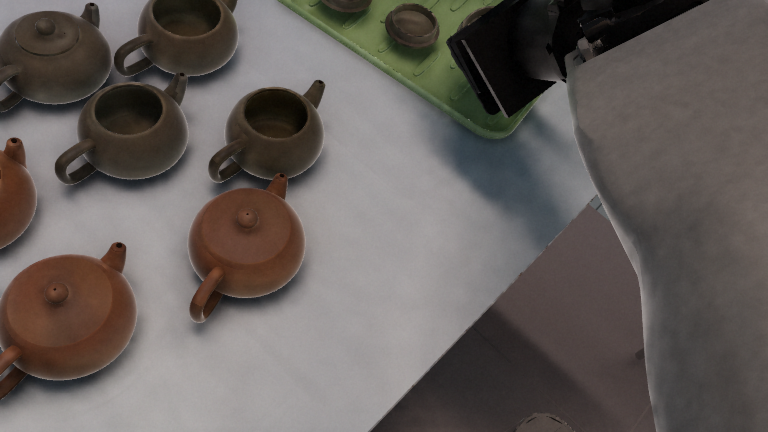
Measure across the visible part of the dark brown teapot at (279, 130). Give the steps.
True size ~ 7.5 cm
Edges: (224, 134), (323, 128)
Size in pixels = sqrt((323 - 224)**2 + (134 - 128)**2) = 99 px
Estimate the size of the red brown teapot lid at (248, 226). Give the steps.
True size ~ 5.7 cm
Edges: (203, 226), (289, 226)
Size in pixels = 289 - 203 = 86 px
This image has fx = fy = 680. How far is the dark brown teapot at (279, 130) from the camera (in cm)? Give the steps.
Depth = focal length * true size / size in pixels = 680 * 7.5 / 99 = 51.5 cm
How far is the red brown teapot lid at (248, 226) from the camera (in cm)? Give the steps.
Depth = focal length * true size / size in pixels = 680 * 5.7 / 86 = 45.1 cm
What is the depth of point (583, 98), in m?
0.30
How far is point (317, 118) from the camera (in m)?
0.52
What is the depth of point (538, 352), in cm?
132.3
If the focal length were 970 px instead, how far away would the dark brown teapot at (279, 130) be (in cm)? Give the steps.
Depth = focal length * true size / size in pixels = 970 * 7.5 / 99 = 73.5 cm
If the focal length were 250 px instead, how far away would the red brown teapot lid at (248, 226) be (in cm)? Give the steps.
Depth = focal length * true size / size in pixels = 250 * 5.7 / 86 = 16.6 cm
